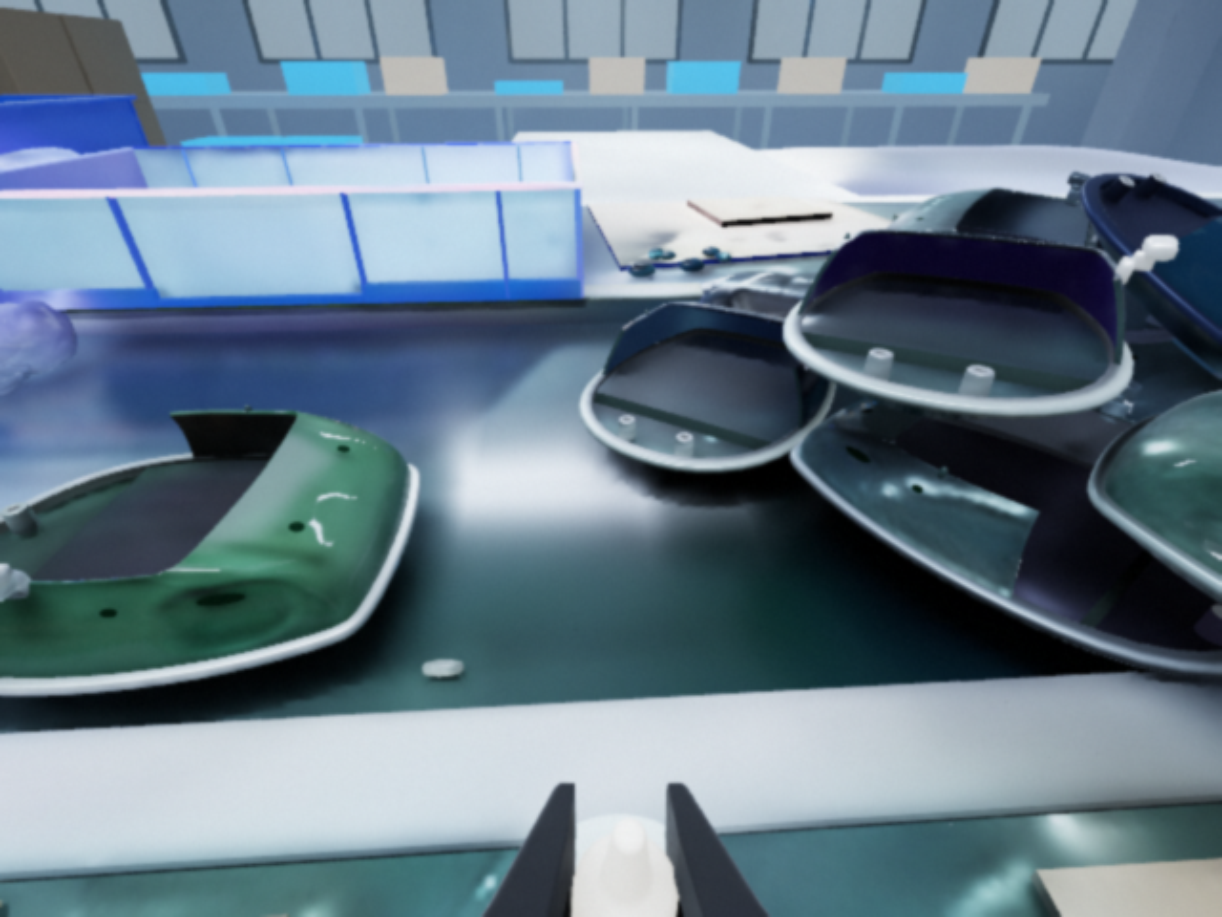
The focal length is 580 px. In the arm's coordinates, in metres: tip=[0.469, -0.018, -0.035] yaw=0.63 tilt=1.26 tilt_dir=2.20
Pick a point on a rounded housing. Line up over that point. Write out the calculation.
Rounded housing: at (936, 323)
Where the gripper would land: (620, 846)
Gap right in the image ≈ 0.159 m
Gap up in the image ≈ 0.222 m
Image right, in the arm's axes = (cos(yaw), sin(yaw)) = (cos(0.63), sin(0.63)) = (0.808, 0.589)
Image up, in the arm's axes = (-sin(yaw), cos(yaw)) = (-0.589, 0.808)
Move = gap right × image right + gap up × image up = 0.159 × (0.808, 0.589) + 0.222 × (-0.589, 0.808) = (-0.002, 0.273) m
Target = tip + move = (0.469, -0.018) + (-0.002, 0.273) = (0.467, 0.255) m
Distance to move = √((-0.002)² + 0.273²) = 0.273 m
Lined up before the move (within 0.02 m)? 0.273 ≥ 0.02, so no
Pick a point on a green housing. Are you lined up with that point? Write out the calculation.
Green housing: at (94, 562)
Where the gripper would land: (620, 846)
Gap right in the image ≈ -0.212 m
Gap up in the image ≈ 0.122 m
Image right, in the arm's axes = (cos(yaw), sin(yaw)) = (cos(0.63), sin(0.63)) = (0.808, 0.589)
Image up, in the arm's axes = (-sin(yaw), cos(yaw)) = (-0.589, 0.808)
Move = gap right × image right + gap up × image up = -0.212 × (0.808, 0.589) + 0.122 × (-0.589, 0.808) = (-0.243, -0.026) m
Target = tip + move = (0.469, -0.018) + (-0.243, -0.026) = (0.226, -0.044) m
Distance to move = √((-0.243)² + (-0.026)²) = 0.244 m
Lined up (within 0.02 m)? 0.244 ≥ 0.02, so no
